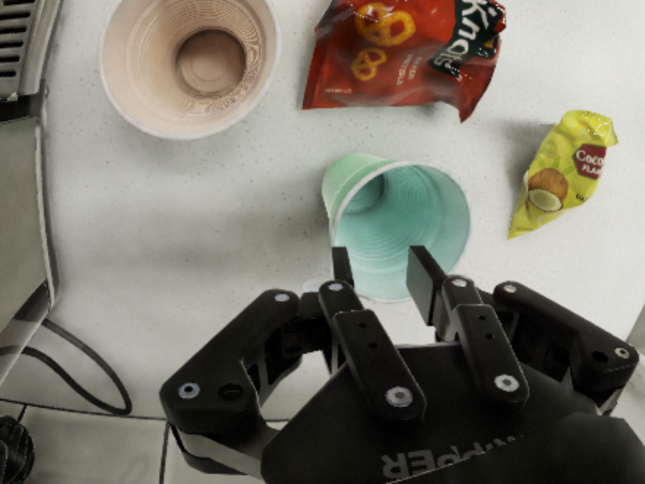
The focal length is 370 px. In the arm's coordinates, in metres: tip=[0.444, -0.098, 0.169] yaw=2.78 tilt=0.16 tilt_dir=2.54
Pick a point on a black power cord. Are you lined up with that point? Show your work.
Black power cord: at (54, 364)
Going straight down, the gripper lands at: (327, 194)
Offset right in the picture: about -0.262 m
Offset up in the picture: about -0.132 m
Picture right, in the arm's axes = (cos(yaw), sin(yaw)) = (cos(2.78), sin(2.78)) = (-0.935, 0.354)
Picture up, in the arm's axes = (-sin(yaw), cos(yaw)) = (-0.354, -0.935)
Move = offset right * picture right + offset up * picture up = -0.262 * (-0.935, 0.354) + (-0.132) * (-0.354, -0.935) = (0.292, 0.031) m
New position = tip + move = (0.444, -0.098) + (0.292, 0.031) = (0.736, -0.067) m
Distance to move = sqrt(0.292^2 + 0.031^2) = 0.294 m
Lined up (within 0.02 m)? 0.294 >= 0.02, so no
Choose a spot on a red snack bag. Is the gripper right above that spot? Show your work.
Red snack bag: at (416, 59)
Going straight down, the gripper lands at: (327, 194)
Offset right in the picture: about 0.063 m
Offset up in the picture: about 0.103 m
Picture right, in the arm's axes = (cos(yaw), sin(yaw)) = (cos(2.78), sin(2.78)) = (-0.935, 0.354)
Picture up, in the arm's axes = (-sin(yaw), cos(yaw)) = (-0.354, -0.935)
Move = offset right * picture right + offset up * picture up = 0.063 * (-0.935, 0.354) + 0.103 * (-0.354, -0.935) = (-0.095, -0.074) m
New position = tip + move = (0.444, -0.098) + (-0.095, -0.074) = (0.349, -0.172) m
Distance to move = sqrt((-0.095)^2 + (-0.074)^2) = 0.120 m
Lined up (within 0.02 m)? 0.120 >= 0.02, so no
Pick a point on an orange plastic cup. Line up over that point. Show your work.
Orange plastic cup: at (163, 31)
Going straight down, the gripper lands at: (327, 194)
Offset right in the picture: about -0.109 m
Offset up in the picture: about 0.124 m
Picture right, in the arm's axes = (cos(yaw), sin(yaw)) = (cos(2.78), sin(2.78)) = (-0.935, 0.354)
Picture up, in the arm's axes = (-sin(yaw), cos(yaw)) = (-0.354, -0.935)
Move = offset right * picture right + offset up * picture up = -0.109 * (-0.935, 0.354) + 0.124 * (-0.354, -0.935) = (0.058, -0.155) m
New position = tip + move = (0.444, -0.098) + (0.058, -0.155) = (0.502, -0.253) m
Distance to move = sqrt(0.058^2 + (-0.155)^2) = 0.165 m
Lined up already (within 0.02 m)? 0.165 >= 0.02, so no
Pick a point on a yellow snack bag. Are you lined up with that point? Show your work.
Yellow snack bag: at (557, 158)
Going straight down, the gripper lands at: (327, 194)
Offset right in the picture: about 0.221 m
Offset up in the picture: about 0.034 m
Picture right, in the arm's axes = (cos(yaw), sin(yaw)) = (cos(2.78), sin(2.78)) = (-0.935, 0.354)
Picture up, in the arm's axes = (-sin(yaw), cos(yaw)) = (-0.354, -0.935)
Move = offset right * picture right + offset up * picture up = 0.221 * (-0.935, 0.354) + 0.034 * (-0.354, -0.935) = (-0.219, 0.046) m
New position = tip + move = (0.444, -0.098) + (-0.219, 0.046) = (0.225, -0.052) m
Distance to move = sqrt((-0.219)^2 + 0.046^2) = 0.224 m
Lined up (within 0.02 m)? 0.224 >= 0.02, so no
